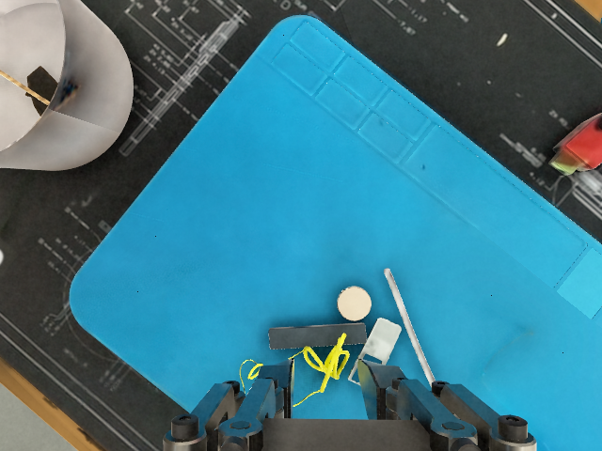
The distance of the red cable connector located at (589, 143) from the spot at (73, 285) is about 0.270 meters.
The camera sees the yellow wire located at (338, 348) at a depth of 0.232 meters.
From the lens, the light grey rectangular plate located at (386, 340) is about 0.239 meters away.
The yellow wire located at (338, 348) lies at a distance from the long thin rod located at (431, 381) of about 0.052 meters.
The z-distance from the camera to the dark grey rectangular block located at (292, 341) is 0.237 meters.
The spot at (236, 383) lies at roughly 0.155 meters from the camera.
